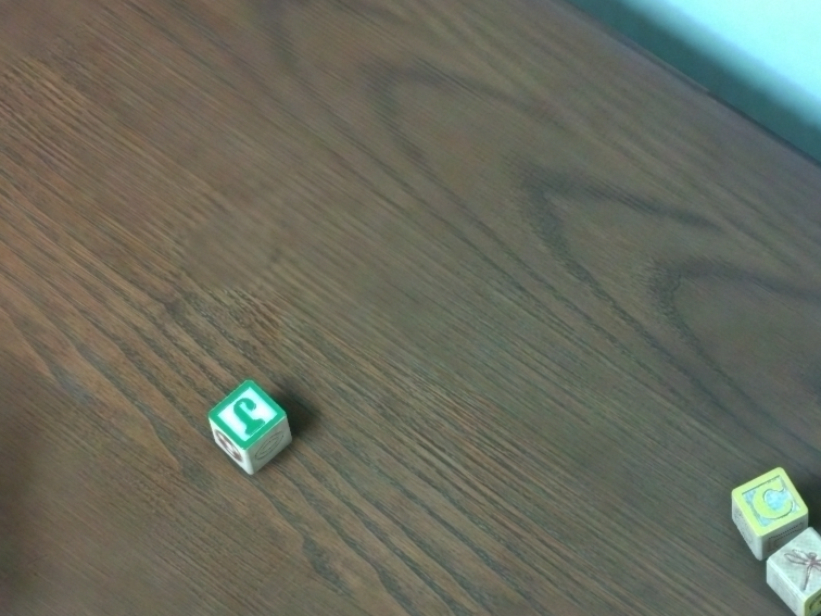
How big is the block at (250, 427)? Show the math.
Real span ≈ 4.2 cm
Edges: (223, 399), (277, 454)
Apparent span = √((277 − 223)² + (454 − 399)²) = 77 px
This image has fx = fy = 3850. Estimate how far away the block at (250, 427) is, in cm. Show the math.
Distance = focal length × real span ÷ apparent span = 3850 × 4.2 ÷ 77 = 210.0 cm
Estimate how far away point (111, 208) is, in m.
2.086
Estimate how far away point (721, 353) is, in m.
2.027
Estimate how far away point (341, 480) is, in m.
2.003
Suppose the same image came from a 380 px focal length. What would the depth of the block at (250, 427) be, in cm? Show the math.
Distance = focal length × real span ÷ apparent span = 380 × 4.2 ÷ 77 = 20.7 cm
